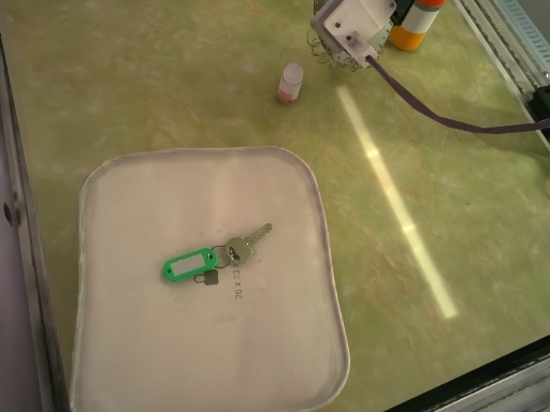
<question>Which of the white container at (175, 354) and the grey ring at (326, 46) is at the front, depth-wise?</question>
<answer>The white container.</answer>
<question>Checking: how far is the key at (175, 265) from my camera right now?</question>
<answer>37.5cm.</answer>
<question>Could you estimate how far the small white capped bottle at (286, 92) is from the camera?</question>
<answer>56.3cm.</answer>
